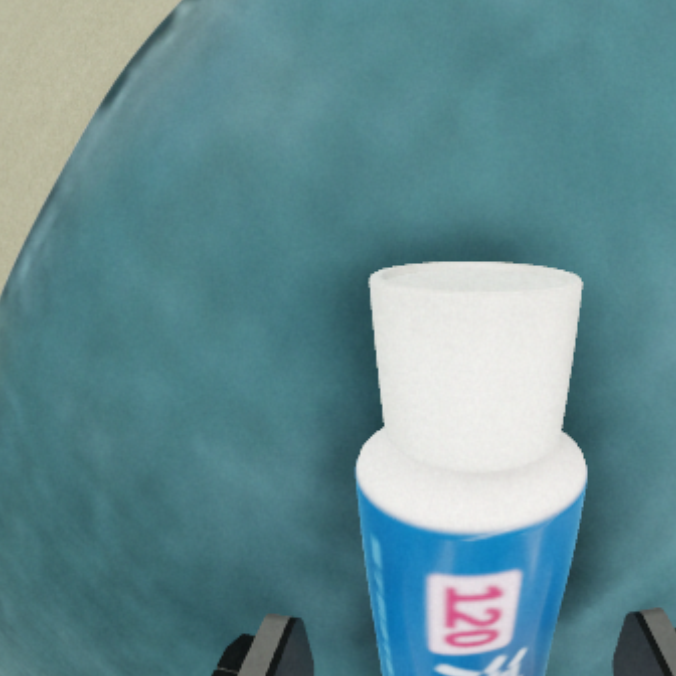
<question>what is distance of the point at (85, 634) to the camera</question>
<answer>Approximately 5.5 inches.</answer>
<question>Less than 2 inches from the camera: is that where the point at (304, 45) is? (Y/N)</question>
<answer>N</answer>
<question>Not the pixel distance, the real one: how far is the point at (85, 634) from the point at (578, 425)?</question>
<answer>That's roughly 7.3 inches.</answer>
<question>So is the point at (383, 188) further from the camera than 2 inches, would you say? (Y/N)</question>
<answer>Y</answer>
